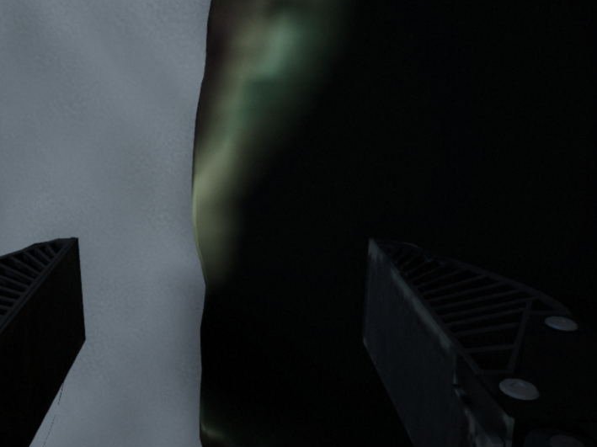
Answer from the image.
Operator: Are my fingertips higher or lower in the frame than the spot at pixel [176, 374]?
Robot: higher
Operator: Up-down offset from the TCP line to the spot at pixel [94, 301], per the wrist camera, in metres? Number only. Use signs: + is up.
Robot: -0.017
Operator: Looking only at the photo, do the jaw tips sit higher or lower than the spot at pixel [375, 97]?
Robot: lower
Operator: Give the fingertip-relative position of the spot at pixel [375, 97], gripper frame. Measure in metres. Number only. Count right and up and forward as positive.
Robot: [+0.039, +0.044, +0.013]
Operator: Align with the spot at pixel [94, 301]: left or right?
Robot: left
